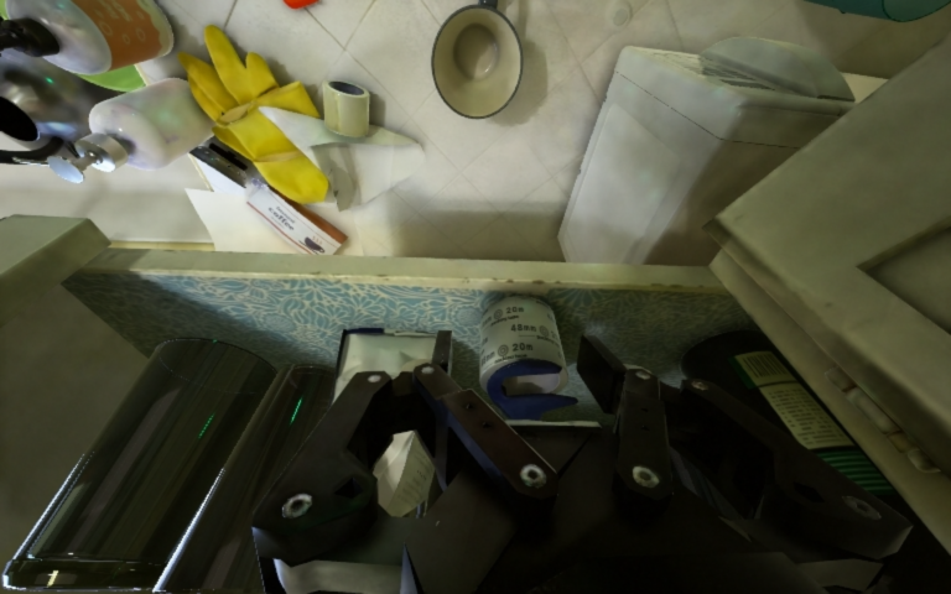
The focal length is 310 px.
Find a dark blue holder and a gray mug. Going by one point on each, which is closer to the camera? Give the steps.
Dark blue holder: at (528, 378), depth ≈ 21.3 cm
Gray mug: at (487, 53), depth ≈ 40.1 cm
Comparison: 21.3 < 40.1
Answer: dark blue holder
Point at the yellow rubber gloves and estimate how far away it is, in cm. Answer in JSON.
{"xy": [238, 89], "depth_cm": 39.5}
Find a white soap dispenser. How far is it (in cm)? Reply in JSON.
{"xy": [133, 119], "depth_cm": 34.2}
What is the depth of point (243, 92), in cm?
39.7
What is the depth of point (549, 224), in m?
0.594
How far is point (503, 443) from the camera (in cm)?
7.8
